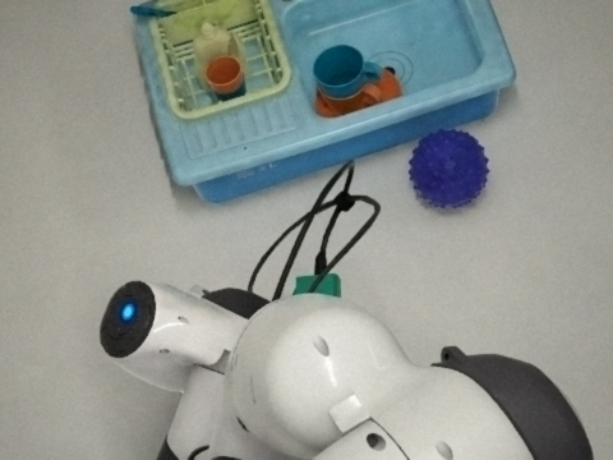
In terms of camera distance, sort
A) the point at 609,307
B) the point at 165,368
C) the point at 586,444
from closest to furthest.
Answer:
the point at 586,444
the point at 165,368
the point at 609,307

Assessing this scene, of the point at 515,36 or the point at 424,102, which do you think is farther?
the point at 515,36

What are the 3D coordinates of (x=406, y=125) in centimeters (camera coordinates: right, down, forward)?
(11.1, -11.6, 176.2)

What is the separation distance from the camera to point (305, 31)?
1856mm

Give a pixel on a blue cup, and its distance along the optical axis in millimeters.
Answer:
[348, 60], 1769 millimeters

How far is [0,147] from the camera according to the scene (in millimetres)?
1906

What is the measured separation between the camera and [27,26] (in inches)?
78.74

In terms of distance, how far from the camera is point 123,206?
72.03 inches

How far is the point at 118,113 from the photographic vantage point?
6.239ft

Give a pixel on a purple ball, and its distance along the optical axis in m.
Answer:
(452, 164), 1.686 m

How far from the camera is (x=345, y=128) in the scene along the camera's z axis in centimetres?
171.0

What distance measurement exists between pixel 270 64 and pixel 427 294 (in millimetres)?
346

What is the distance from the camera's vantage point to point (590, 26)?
6.050 feet

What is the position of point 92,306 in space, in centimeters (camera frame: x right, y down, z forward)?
(-23.9, 8.5, 176.7)

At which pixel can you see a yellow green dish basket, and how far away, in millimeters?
(189, 14), 1830 millimeters

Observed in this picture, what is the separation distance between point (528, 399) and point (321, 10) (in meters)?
0.99

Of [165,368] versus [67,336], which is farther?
[67,336]

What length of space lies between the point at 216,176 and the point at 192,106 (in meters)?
0.14

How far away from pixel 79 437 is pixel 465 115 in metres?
0.56

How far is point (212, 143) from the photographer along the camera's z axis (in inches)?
68.00
